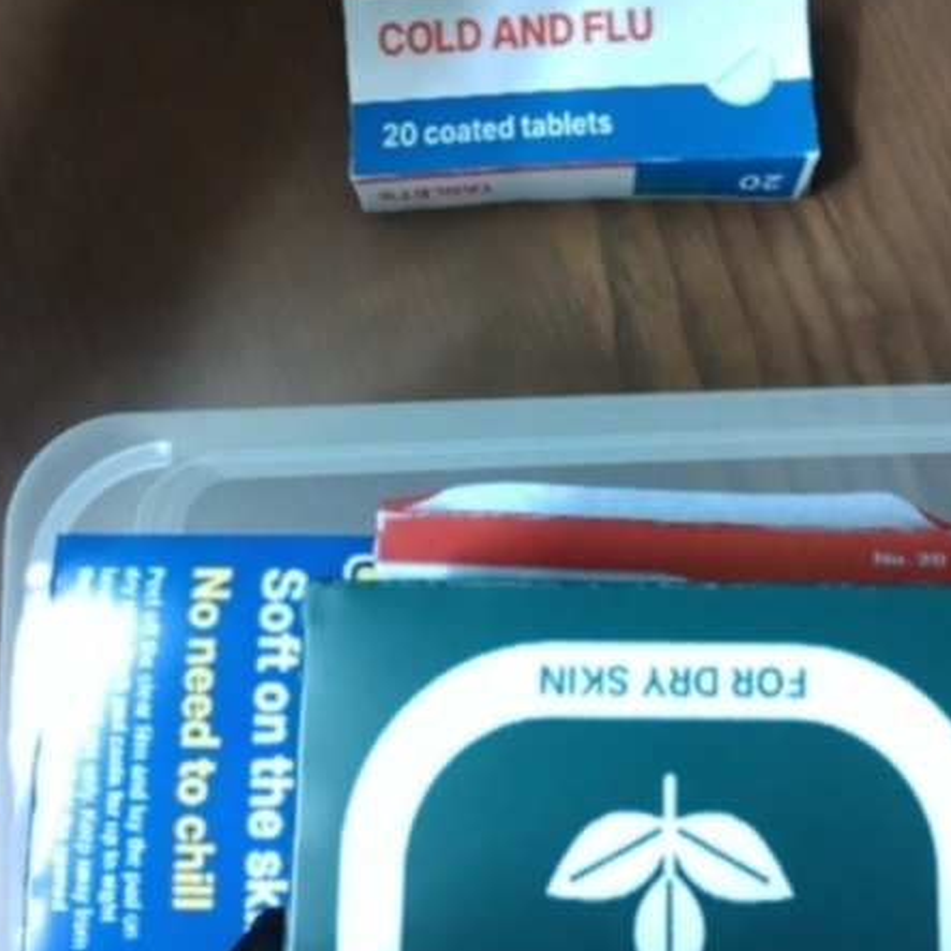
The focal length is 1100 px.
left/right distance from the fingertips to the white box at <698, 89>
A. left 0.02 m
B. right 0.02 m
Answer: B
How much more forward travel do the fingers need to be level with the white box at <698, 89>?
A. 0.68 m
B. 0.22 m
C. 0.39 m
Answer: B
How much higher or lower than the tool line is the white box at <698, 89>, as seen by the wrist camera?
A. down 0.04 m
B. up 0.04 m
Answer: B
